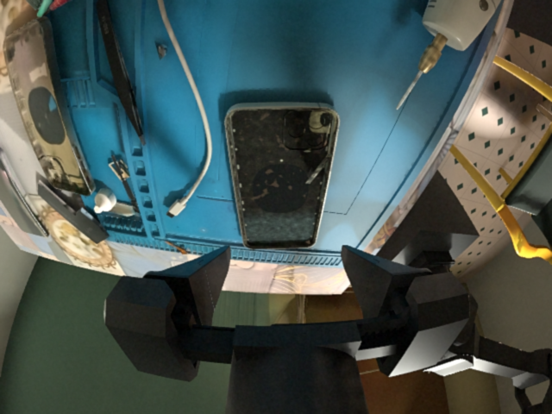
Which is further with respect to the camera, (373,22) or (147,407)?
(147,407)

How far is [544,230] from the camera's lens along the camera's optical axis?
0.617 m

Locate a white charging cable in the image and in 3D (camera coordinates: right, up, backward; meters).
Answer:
(171, 213), at (-0.092, -0.006, -0.199)

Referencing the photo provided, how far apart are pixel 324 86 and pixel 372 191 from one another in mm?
103

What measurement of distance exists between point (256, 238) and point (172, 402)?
3.659 feet

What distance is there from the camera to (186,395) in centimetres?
82.3

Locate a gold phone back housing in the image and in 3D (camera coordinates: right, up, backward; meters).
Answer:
(65, 149), at (-0.170, 0.046, -0.140)

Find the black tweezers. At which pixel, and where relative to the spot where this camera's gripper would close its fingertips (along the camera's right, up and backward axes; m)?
(111, 38), offset (-0.103, 0.131, 0.091)

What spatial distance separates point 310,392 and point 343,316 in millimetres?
1763

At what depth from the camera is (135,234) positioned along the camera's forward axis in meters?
0.226

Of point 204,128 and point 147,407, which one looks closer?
point 204,128

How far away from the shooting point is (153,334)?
0.084 m

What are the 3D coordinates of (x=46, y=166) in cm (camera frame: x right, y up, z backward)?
(-21.6, 3.9, -15.3)

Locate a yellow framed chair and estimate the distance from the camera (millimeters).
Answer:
[528,185], 524 millimeters

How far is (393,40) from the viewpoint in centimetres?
10.8

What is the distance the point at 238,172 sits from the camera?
17.6 cm

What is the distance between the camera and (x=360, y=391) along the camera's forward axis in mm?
67

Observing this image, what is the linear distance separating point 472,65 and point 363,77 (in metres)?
0.085

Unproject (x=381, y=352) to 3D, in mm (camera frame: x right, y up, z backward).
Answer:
(53, -73, -98)

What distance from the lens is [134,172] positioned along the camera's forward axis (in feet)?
0.552

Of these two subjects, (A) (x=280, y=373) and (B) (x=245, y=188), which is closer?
(A) (x=280, y=373)
